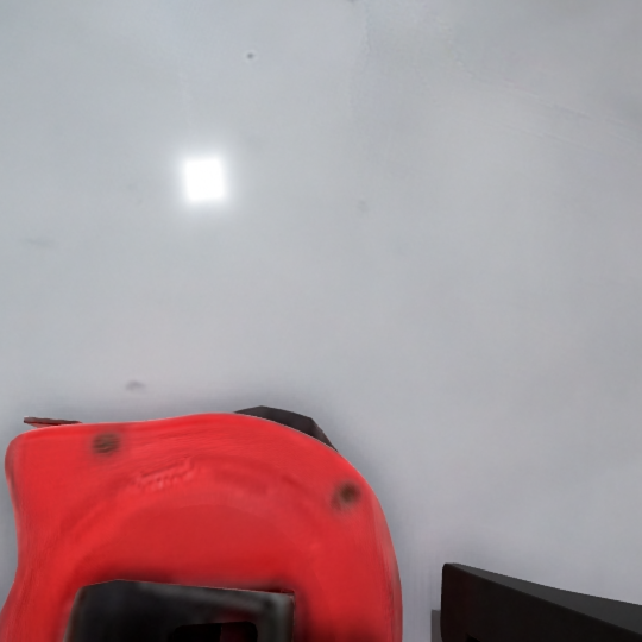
How far does the arm still need to advance before the fingertips are even with point <455, 348>? Use inches.
Answer:
about 1.4 inches
With a tolerance of 1 inch, is the gripper pointed at point <455, 348>? (yes/no)
Answer:
no
how far forward must the claw go to be level with point <251, 88>
Use inches.
Answer:
about 2.3 inches
Tell me if point <30, 335> is further right than the fingers. (yes/no)
Answer:
no
